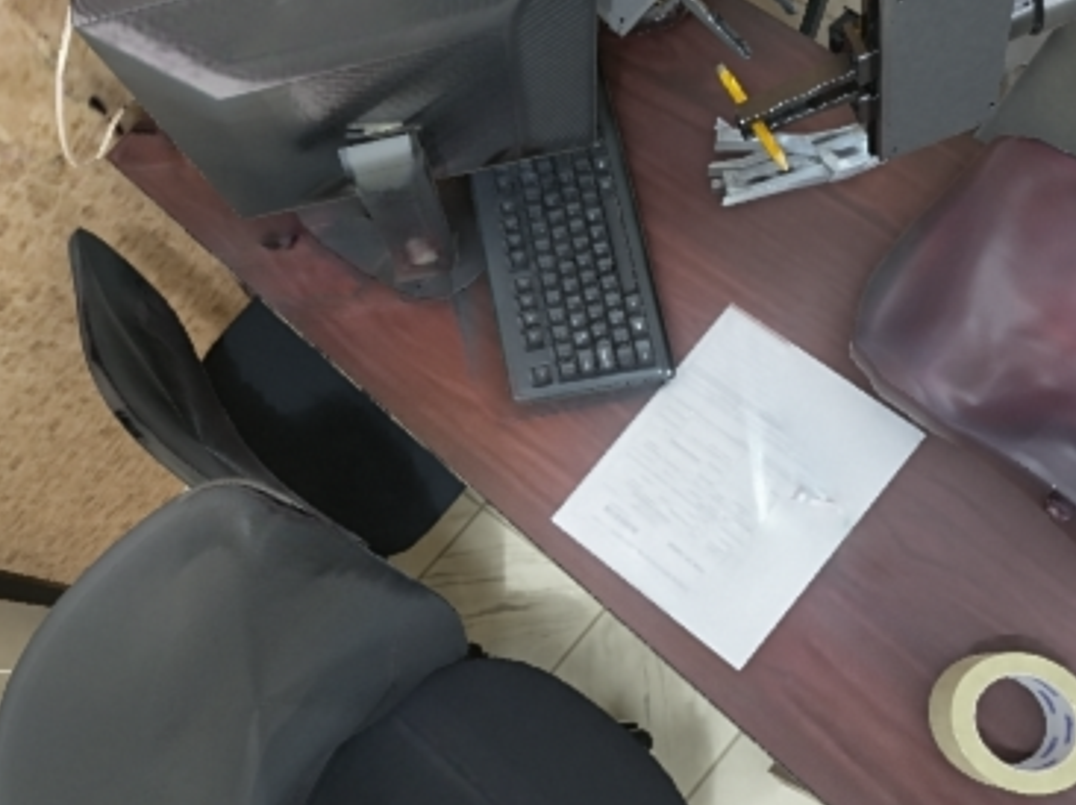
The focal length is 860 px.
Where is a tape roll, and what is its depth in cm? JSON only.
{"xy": [951, 694], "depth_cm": 71.4}
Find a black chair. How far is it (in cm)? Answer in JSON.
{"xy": [207, 747], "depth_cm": 89.2}
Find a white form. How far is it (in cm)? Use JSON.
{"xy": [709, 462], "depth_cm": 82.7}
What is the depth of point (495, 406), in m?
0.876
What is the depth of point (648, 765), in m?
1.048
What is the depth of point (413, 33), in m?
0.620
